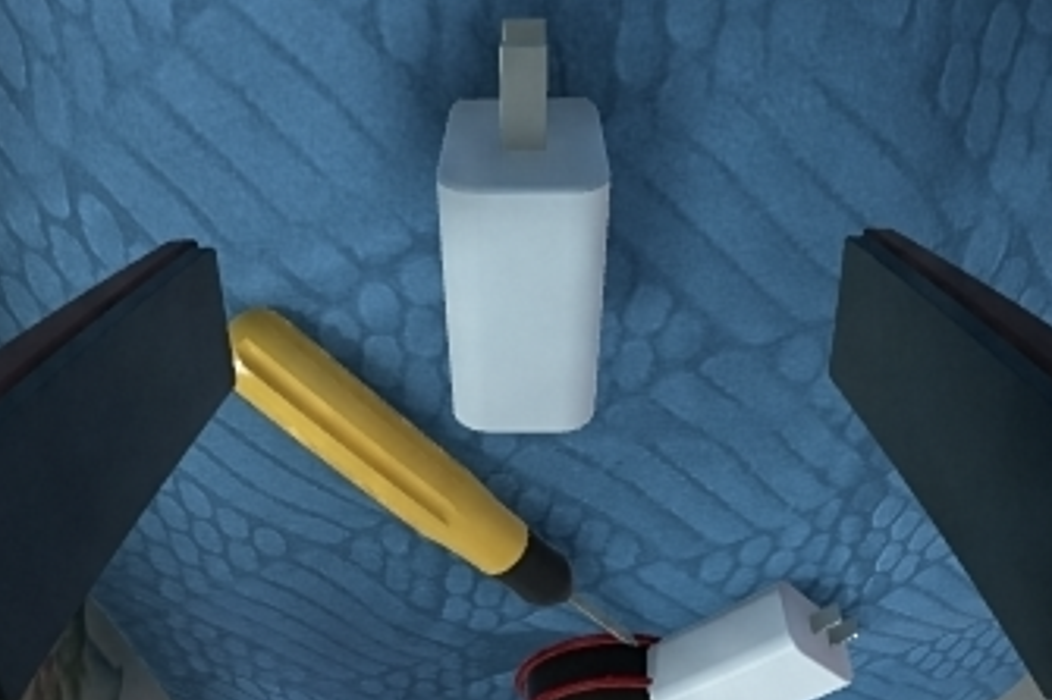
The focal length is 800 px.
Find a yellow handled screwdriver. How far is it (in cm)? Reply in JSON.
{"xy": [337, 406], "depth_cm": 16.0}
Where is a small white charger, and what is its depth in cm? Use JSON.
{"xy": [494, 183], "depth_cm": 10.4}
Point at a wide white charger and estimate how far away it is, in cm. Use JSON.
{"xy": [780, 670], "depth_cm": 21.1}
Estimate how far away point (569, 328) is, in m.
0.118
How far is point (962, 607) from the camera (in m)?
0.238
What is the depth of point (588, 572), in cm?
22.1
